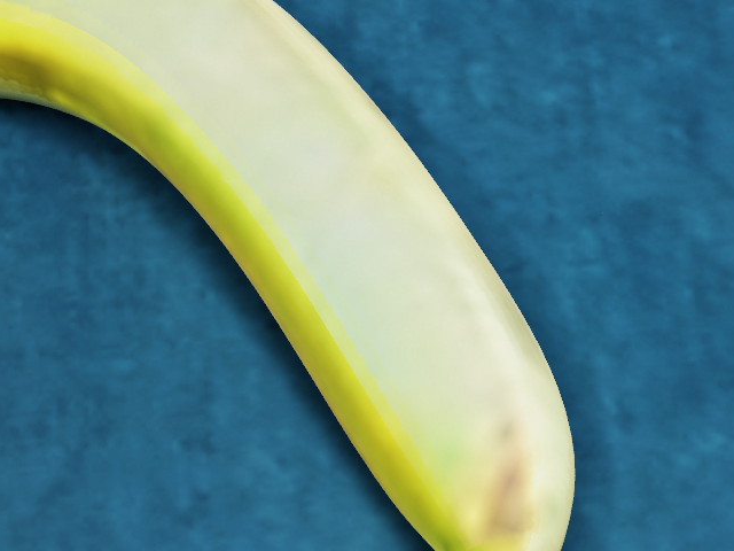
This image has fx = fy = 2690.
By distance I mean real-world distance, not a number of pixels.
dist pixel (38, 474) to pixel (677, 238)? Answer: 11.7 centimetres
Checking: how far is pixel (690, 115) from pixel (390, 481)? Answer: 9.6 centimetres
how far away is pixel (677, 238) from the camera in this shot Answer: 46.8 centimetres
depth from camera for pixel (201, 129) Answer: 45.8 centimetres
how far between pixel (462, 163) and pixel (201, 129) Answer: 5.2 centimetres
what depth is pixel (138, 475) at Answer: 45.0 centimetres
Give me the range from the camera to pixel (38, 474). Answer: 45.2 centimetres
